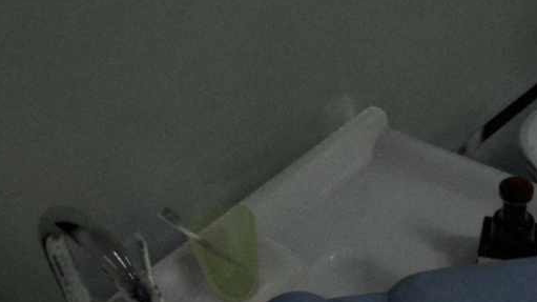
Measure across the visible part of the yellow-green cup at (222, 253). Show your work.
Actual size ≈ 6.8 cm
Opposite edges: (196, 256), (258, 250)
Size in pixels = √((258 − 196)² + (256 − 250)²) = 62 px
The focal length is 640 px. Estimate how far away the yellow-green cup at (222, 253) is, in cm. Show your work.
Distance = focal length × actual size / size in pixels = 640 × 6.8 / 62 = 70.2 cm
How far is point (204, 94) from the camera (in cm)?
89.3
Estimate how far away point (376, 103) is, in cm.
118.2
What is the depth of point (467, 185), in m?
0.858
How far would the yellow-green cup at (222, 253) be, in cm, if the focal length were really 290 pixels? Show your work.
Distance = focal length × actual size / size in pixels = 290 × 6.8 / 62 = 31.8 cm
